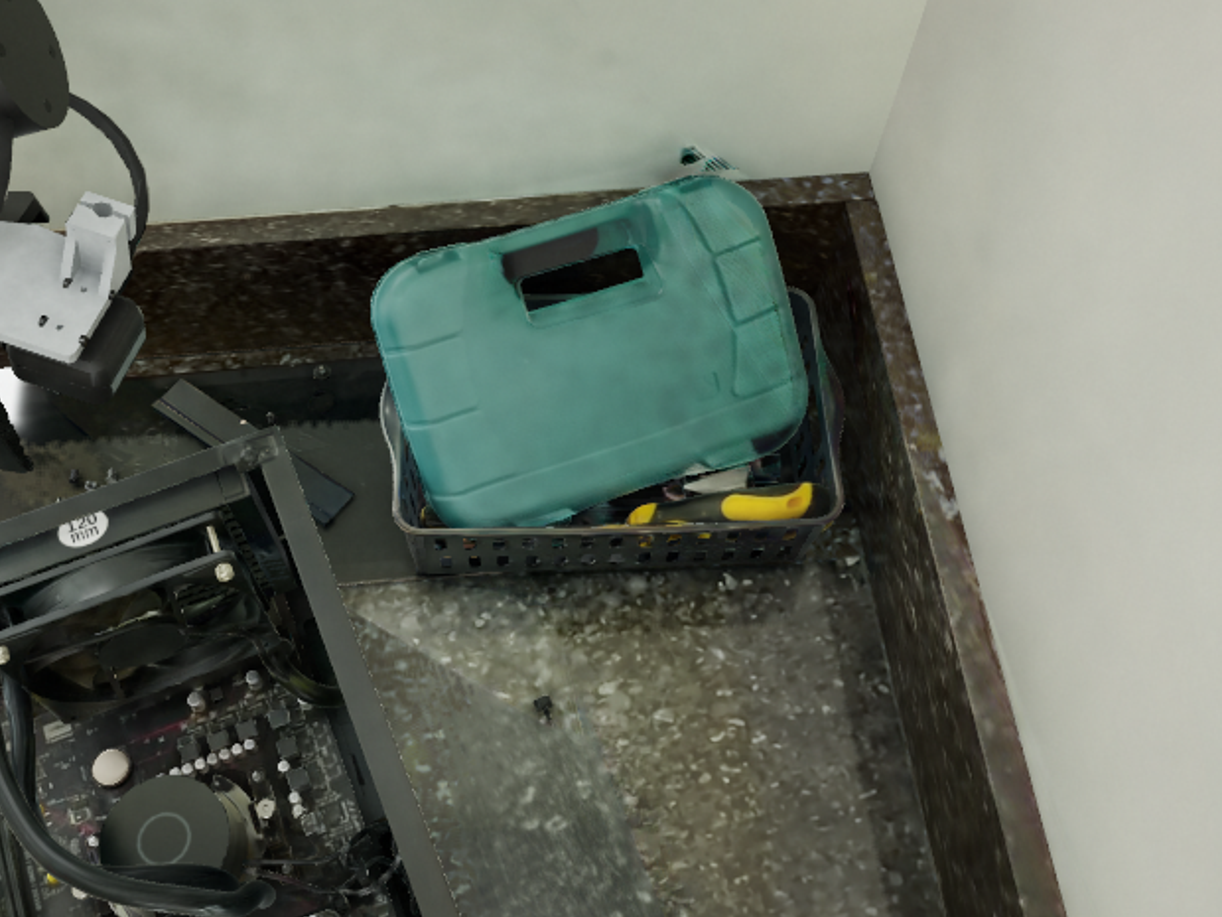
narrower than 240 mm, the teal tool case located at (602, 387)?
yes
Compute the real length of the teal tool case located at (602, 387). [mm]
I'd guess 238 mm.
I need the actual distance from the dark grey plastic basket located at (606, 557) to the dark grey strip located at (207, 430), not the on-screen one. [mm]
About 277 mm.
